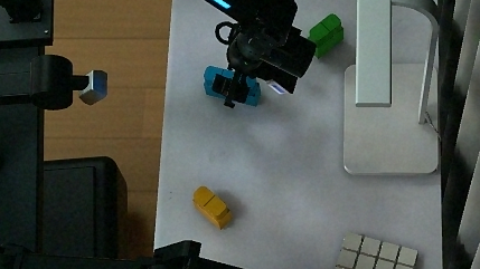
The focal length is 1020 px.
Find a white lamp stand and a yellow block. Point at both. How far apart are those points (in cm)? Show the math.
White lamp stand: at (379, 119), depth ≈ 178.3 cm
Yellow block: at (207, 203), depth ≈ 169.8 cm
Offset across the image ≈ 32.7 cm
Depth offset = 178.3 - 169.8 = 8.5 cm
Total distance = √(offset across the image² + depth offset²) = √(32.7² + 8.5²) = 33.8 cm
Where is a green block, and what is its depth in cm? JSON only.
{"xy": [333, 28], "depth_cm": 179.7}
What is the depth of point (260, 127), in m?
1.80
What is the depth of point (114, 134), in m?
2.63
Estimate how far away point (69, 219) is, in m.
2.28
